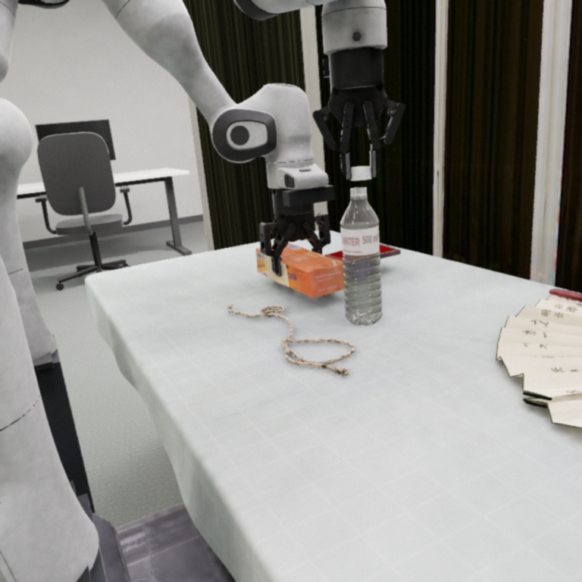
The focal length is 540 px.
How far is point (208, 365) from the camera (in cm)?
76.0
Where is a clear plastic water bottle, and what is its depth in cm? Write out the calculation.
Position in the image: (361, 311)
Edge pixels: (357, 187), (364, 325)
Apparent size = √((364 − 357)² + (325 − 187)²) = 138 px
Physical size ≈ 21.2 cm
Depth = focal length × physical size ÷ apparent size = 540 × 21.2 ÷ 138 = 83.0 cm
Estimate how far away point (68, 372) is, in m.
2.60
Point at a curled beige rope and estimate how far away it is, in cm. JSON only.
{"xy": [283, 343], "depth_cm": 78.3}
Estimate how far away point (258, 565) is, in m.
0.42
